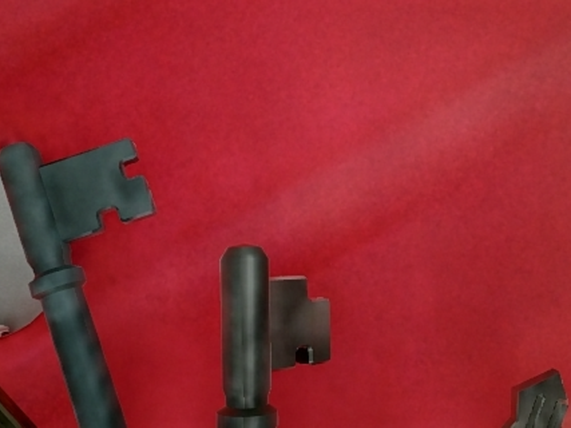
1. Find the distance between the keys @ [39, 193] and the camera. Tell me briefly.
Roughly 83 millimeters from the viewpoint.
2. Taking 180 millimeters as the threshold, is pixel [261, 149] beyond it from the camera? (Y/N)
N.
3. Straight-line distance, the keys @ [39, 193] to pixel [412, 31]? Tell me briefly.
Estimated: 67 millimeters.
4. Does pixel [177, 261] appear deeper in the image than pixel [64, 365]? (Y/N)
Y.
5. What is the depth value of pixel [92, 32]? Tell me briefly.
Around 126 millimeters.
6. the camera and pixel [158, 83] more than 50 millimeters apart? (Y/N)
Y.
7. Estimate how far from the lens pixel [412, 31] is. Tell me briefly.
Pixel [412, 31] sits about 122 millimeters away.
